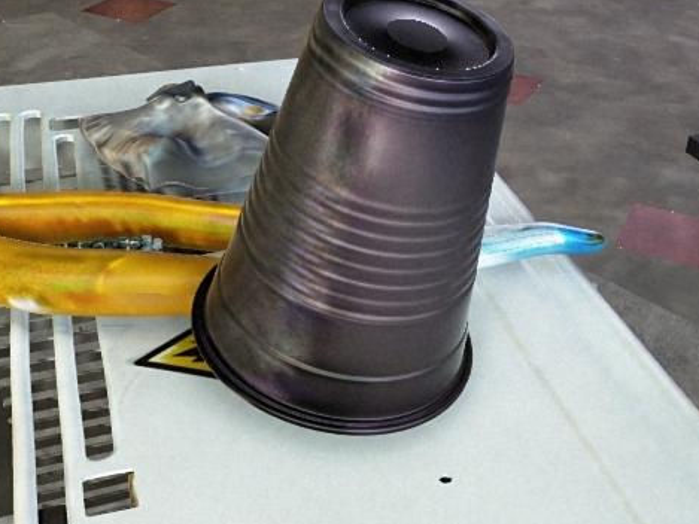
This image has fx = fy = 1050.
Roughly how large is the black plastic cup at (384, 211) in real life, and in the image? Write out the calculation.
Actual span ≈ 11.2 cm
Opposite edges: (294, 424), (473, 5)
Span in the image = √((473 − 294)² + (424 − 5)²) = 456 px
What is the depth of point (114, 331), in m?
0.31
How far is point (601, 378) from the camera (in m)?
0.30
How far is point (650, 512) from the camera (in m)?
0.25
